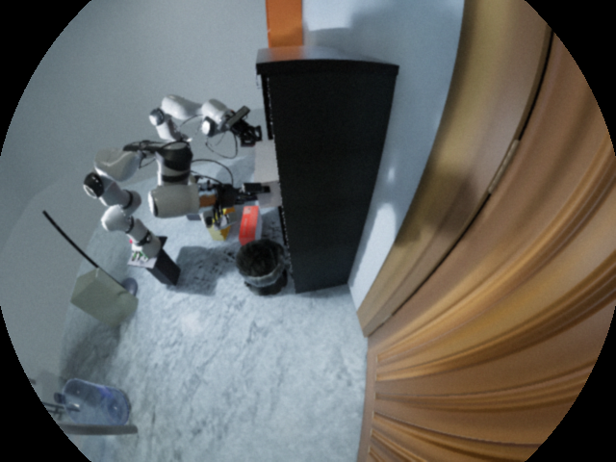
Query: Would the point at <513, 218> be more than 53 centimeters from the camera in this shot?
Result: no
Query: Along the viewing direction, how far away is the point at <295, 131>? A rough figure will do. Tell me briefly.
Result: The camera is 52 centimeters from the point at <295, 131>.
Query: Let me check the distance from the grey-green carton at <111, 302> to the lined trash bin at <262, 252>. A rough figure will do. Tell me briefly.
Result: Roughly 111 centimeters in a straight line.
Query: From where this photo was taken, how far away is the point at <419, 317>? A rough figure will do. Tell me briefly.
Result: Maybe 53 centimeters.
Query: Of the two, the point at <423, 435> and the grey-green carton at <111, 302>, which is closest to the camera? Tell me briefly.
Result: The point at <423, 435> is closer to the camera.
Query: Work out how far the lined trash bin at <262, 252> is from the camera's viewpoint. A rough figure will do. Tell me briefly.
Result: About 130 centimeters from the camera.
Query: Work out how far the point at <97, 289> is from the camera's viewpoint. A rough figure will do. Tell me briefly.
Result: Roughly 84 centimeters.
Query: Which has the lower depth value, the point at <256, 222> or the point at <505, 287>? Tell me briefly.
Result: The point at <505, 287>.
